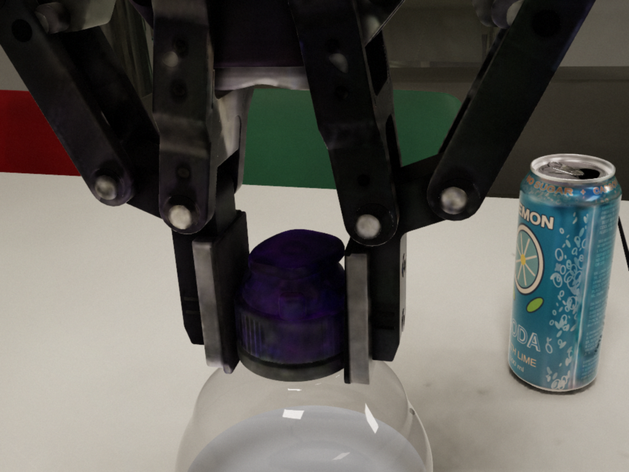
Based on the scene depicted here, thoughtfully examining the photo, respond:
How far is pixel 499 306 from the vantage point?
0.64 m

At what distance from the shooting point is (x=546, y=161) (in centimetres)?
50.1

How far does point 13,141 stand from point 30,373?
3.372 feet

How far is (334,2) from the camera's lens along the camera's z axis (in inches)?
5.16

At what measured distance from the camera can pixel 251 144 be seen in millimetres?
1364

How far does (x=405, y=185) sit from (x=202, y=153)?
45mm

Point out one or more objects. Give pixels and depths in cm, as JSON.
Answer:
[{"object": "blue can", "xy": [580, 274], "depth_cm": 47.6}]

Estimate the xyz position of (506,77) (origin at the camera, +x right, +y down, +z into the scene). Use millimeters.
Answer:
(37, -30, 135)

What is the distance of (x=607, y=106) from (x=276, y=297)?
1801mm

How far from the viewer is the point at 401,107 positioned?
127.7 centimetres

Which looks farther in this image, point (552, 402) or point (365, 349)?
point (552, 402)

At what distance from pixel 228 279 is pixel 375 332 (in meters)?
0.04

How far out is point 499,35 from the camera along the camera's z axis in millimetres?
153

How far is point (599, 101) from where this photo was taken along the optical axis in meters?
1.78

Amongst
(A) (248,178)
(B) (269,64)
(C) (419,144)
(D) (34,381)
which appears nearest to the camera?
(B) (269,64)

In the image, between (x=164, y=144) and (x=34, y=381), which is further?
(x=34, y=381)

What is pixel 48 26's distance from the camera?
0.504 feet

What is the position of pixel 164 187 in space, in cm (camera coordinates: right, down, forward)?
(-3.4, -1.1, 16.1)
